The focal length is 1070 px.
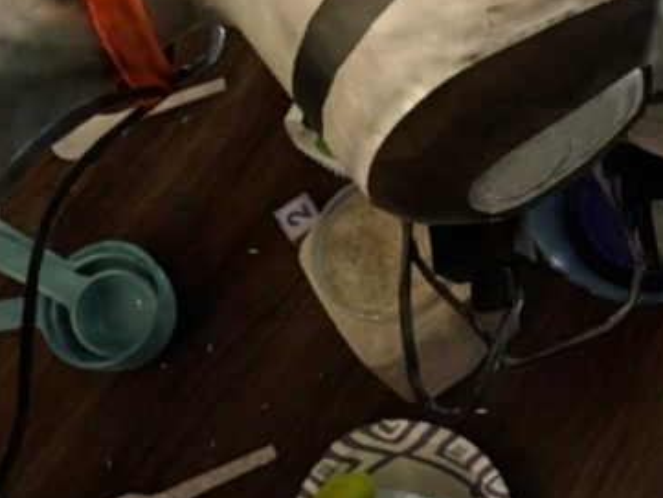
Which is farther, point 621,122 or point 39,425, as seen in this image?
point 39,425

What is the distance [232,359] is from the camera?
0.784 m

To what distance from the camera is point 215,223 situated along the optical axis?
82.7cm

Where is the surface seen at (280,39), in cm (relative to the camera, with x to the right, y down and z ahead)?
(-1.6, -6.8, 35.1)

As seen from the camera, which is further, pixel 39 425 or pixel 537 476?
pixel 39 425

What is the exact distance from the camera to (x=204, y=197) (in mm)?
837

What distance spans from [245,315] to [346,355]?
85 millimetres

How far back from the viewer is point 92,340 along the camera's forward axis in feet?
2.570

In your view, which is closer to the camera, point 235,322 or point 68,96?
point 68,96

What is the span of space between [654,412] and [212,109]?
417 millimetres

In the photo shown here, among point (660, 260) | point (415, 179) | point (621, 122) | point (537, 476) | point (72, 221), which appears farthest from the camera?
point (72, 221)

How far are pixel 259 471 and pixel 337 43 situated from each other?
47.6 centimetres

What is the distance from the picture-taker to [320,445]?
2.437 ft

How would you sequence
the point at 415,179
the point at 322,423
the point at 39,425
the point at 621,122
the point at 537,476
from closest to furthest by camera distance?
the point at 415,179 < the point at 621,122 < the point at 537,476 < the point at 322,423 < the point at 39,425

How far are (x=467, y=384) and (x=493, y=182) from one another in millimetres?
409

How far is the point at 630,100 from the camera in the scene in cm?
34.2

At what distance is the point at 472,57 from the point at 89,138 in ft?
2.038

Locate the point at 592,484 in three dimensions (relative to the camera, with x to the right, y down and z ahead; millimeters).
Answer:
(170, 153, 681)

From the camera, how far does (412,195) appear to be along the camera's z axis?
33.6 centimetres

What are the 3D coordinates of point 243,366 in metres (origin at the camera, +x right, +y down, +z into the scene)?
(-0.063, 0.085, 0.780)

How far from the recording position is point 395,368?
2.094 feet

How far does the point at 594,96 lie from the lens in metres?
0.317

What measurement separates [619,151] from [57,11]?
0.241m
